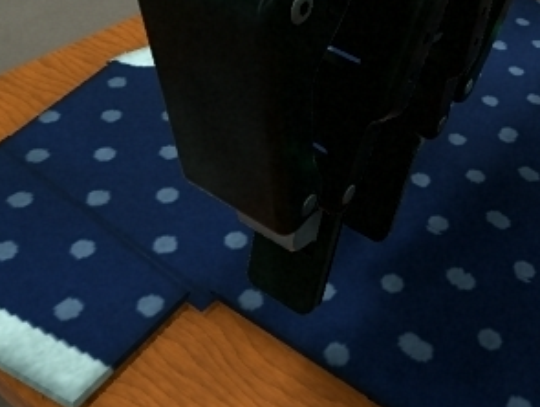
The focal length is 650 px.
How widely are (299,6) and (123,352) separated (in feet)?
0.502

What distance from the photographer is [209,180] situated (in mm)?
133

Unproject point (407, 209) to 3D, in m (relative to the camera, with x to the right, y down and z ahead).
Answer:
(0.056, 0.003, 0.262)

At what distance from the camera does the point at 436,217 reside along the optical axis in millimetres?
260

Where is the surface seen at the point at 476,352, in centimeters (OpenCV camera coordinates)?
(7.0, 5.1, 21.6)

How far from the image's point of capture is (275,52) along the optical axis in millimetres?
94

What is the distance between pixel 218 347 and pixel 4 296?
0.072 meters

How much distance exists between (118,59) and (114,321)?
0.153 metres

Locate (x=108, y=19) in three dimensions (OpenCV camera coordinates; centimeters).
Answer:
(-11.6, -13.6, 49.8)

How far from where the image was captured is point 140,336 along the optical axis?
221mm

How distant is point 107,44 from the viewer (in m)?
0.347

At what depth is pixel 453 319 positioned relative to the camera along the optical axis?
225mm

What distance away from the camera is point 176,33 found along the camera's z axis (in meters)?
0.104

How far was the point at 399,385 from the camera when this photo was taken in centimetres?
20.8

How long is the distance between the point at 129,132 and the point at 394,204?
140 mm

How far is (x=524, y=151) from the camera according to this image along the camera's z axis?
290 millimetres
